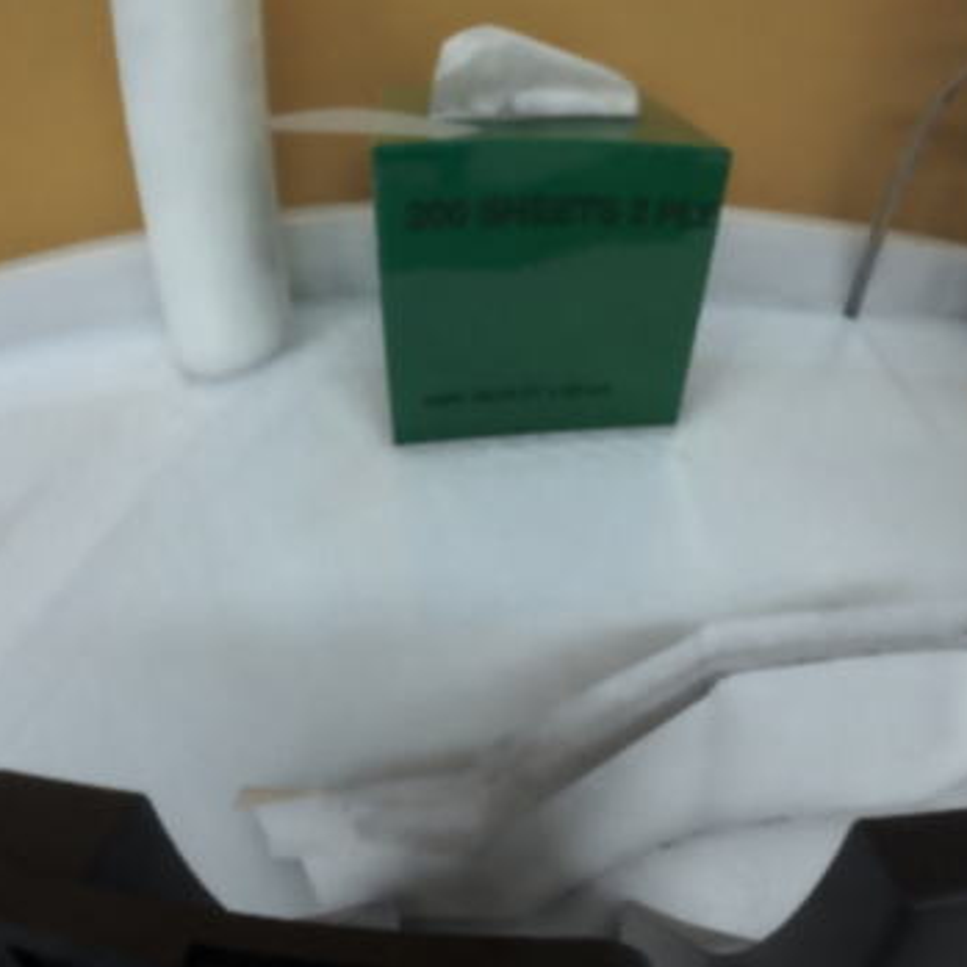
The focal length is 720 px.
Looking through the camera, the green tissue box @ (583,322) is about 24 centimetres away.
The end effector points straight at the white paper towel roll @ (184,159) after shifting 13 centimetres left and 19 centimetres up.
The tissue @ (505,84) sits 24 centimetres from the gripper's fingertips.
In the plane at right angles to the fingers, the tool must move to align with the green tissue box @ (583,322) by 2 centimetres right and 11 centimetres up.
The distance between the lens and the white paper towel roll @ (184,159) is 22 centimetres.
